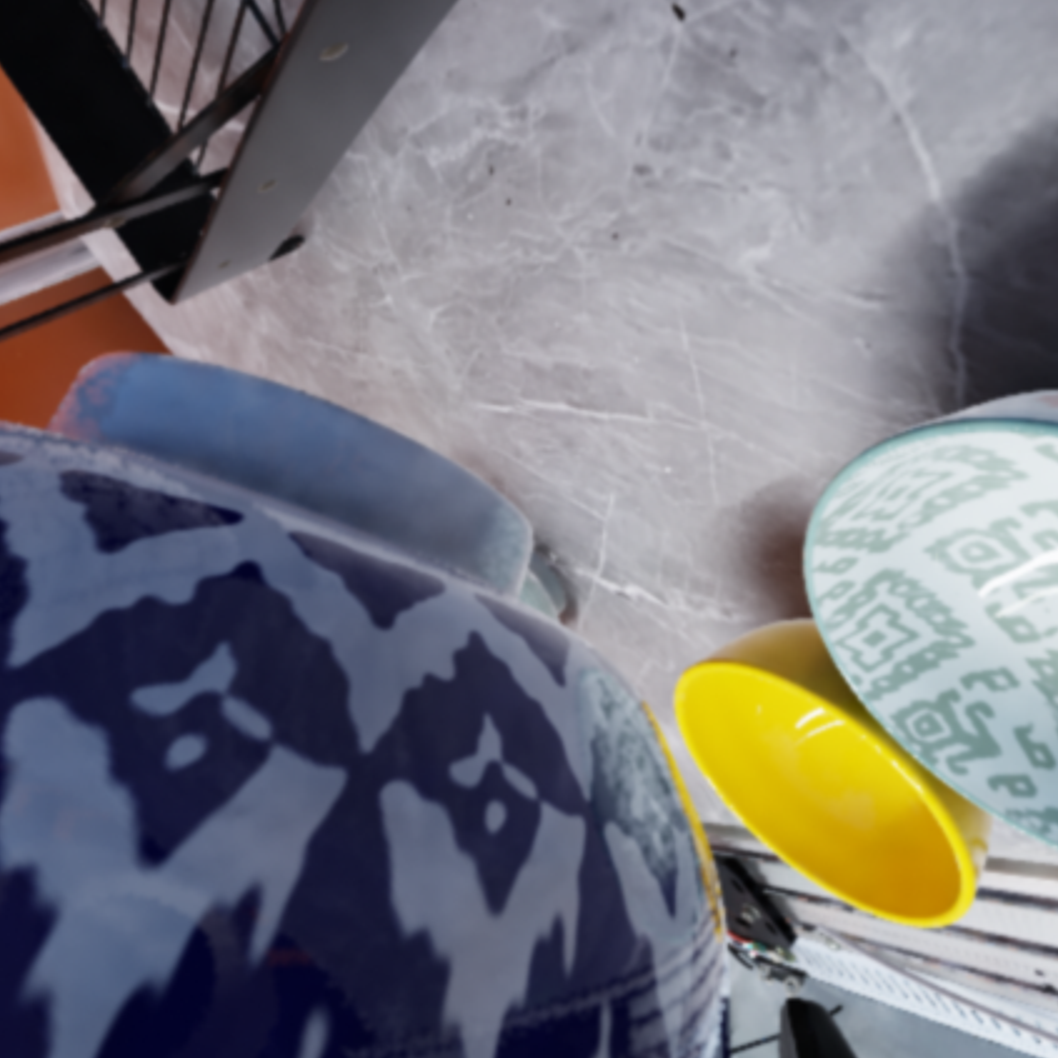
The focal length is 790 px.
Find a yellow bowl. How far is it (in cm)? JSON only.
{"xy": [859, 786], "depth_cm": 30.1}
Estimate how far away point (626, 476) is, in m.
0.334
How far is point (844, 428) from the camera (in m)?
0.238
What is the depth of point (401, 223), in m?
0.338
